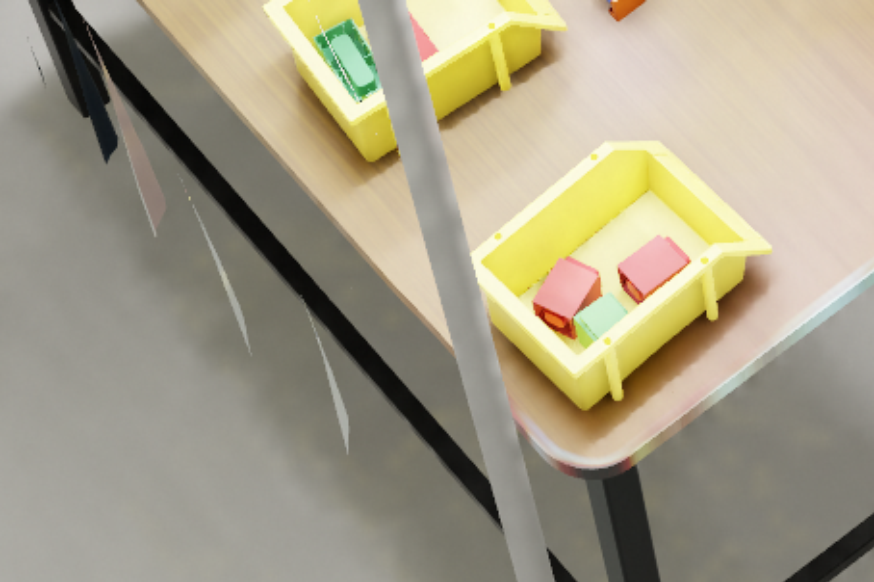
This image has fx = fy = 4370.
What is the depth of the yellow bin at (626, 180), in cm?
297.8
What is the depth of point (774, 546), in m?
3.707
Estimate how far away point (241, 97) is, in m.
3.081
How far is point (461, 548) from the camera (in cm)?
373.4
